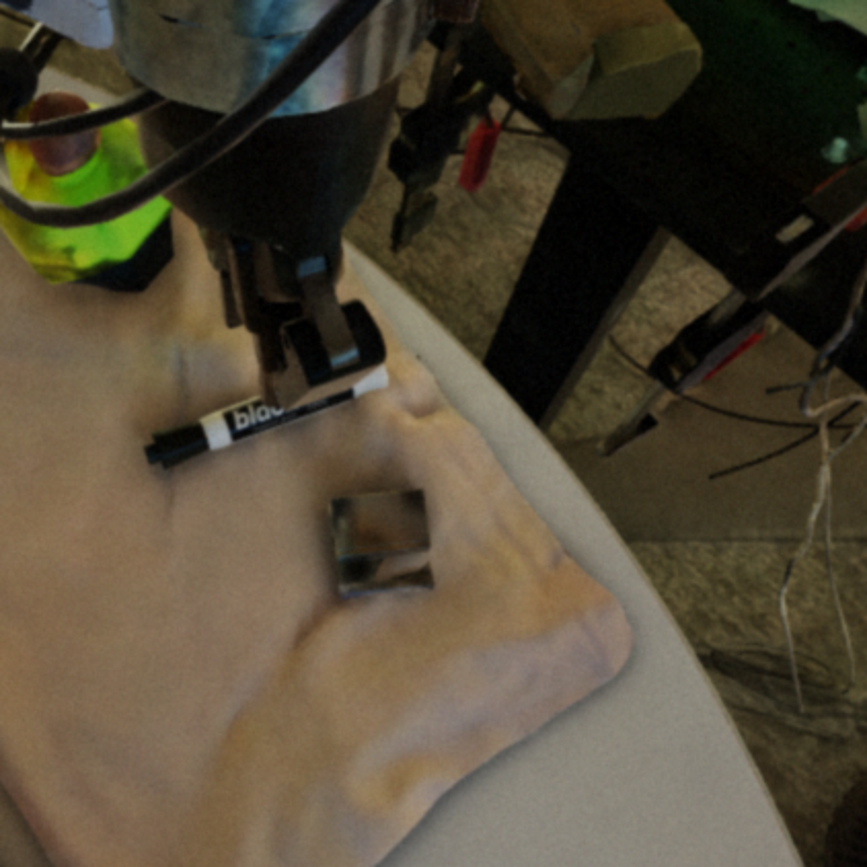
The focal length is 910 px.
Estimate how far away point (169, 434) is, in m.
0.42
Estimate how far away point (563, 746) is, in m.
0.39
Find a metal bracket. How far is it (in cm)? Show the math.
Position in the image: (385, 522)
Opposite edges: (375, 493), (387, 593)
Size in pixels = √((387 - 375)² + (593 - 493)²) = 101 px
Physical size ≈ 4.5 cm
Depth = focal length · physical size / size in pixels = 910 · 4.5 / 101 = 40.5 cm
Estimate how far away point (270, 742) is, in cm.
37.7
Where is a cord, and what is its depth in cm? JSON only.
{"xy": [814, 366], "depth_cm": 48.2}
